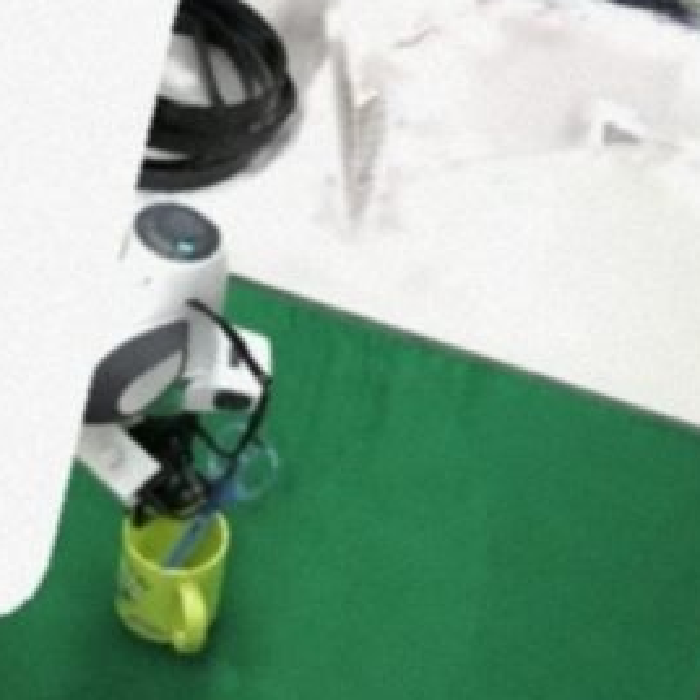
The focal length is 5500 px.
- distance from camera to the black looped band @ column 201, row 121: 4.84 m
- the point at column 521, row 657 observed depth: 4.55 m
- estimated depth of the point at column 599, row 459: 4.70 m
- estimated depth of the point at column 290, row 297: 4.83 m
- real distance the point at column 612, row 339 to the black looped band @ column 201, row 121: 0.41 m
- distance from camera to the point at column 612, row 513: 4.67 m
